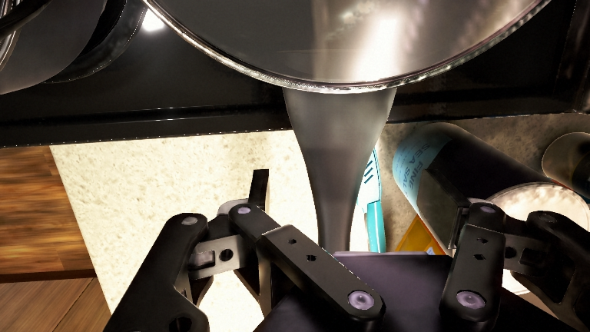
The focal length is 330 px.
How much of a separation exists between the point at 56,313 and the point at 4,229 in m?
0.452

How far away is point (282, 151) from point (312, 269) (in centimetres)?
24.5

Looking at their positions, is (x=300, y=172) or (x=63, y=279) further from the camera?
(x=63, y=279)

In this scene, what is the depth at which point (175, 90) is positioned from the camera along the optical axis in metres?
0.251

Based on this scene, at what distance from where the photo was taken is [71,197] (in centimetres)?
33.6

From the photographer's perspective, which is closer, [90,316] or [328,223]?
[328,223]

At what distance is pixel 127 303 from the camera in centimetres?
7.8

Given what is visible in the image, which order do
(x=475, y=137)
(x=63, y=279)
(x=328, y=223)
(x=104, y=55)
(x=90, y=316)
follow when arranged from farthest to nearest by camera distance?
1. (x=63, y=279)
2. (x=90, y=316)
3. (x=475, y=137)
4. (x=104, y=55)
5. (x=328, y=223)

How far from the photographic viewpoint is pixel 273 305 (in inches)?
4.04

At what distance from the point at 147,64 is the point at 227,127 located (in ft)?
0.242

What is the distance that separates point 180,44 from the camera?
23.8cm

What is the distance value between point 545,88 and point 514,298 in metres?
0.240

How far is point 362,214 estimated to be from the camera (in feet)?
1.165

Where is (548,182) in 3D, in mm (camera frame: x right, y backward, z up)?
(150, -193, -10)

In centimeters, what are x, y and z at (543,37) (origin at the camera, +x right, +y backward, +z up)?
(18.5, -24.3, 9.6)

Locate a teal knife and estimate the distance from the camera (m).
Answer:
(376, 212), 0.340 m

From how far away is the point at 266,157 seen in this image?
1.069 feet

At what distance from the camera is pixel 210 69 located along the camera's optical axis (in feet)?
0.804
